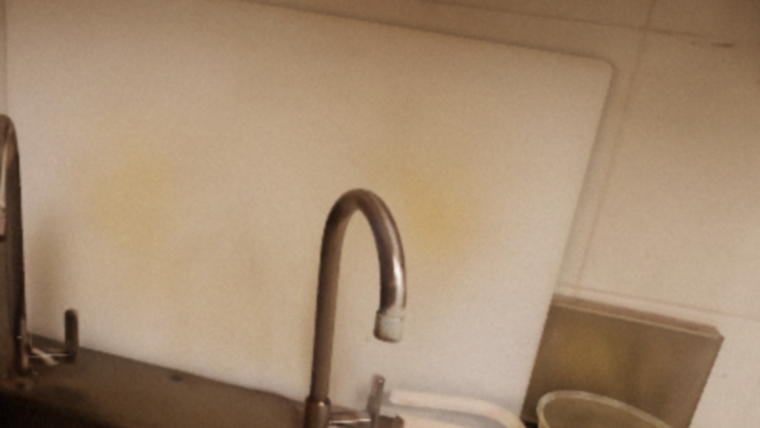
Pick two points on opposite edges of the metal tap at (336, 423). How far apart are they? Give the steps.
Physical size ≈ 6.7 cm
Edge pixels: (302, 420), (369, 426)
Apparent size = √((369 − 302)² + (426 − 420)²) = 67 px
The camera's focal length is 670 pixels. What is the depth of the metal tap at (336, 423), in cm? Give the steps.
Depth = focal length × physical size / apparent size = 670 × 6.7 / 67 = 67.0 cm
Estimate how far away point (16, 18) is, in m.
0.654
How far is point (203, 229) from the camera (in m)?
0.682
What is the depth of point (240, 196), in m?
0.668
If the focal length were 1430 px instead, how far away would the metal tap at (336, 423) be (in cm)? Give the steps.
Depth = focal length × physical size / apparent size = 1430 × 6.7 / 67 = 143.0 cm
